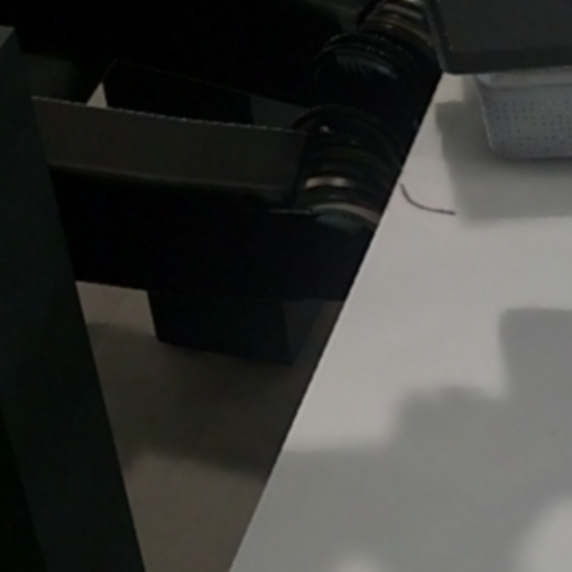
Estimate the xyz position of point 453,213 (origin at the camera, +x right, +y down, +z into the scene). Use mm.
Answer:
(101, -44, 1302)

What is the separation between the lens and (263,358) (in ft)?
7.553

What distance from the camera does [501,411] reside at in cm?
117.9

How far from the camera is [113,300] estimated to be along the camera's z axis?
2.406 meters

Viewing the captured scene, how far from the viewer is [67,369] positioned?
1.763 meters

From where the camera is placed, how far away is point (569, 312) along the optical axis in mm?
1228

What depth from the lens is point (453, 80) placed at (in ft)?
4.581

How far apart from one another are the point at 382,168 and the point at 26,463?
1.186 feet

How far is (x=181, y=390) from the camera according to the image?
229.1 centimetres

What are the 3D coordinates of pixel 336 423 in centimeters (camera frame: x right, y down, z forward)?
(2.8, 7.5, 118.6)

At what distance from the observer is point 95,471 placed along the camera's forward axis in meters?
1.850

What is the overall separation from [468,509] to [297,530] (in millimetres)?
89

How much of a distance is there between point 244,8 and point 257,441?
539 millimetres

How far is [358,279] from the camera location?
126.8 cm

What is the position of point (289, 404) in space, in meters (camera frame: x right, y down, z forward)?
(0.003, 0.123, 2.258)

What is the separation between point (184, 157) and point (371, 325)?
0.483 m
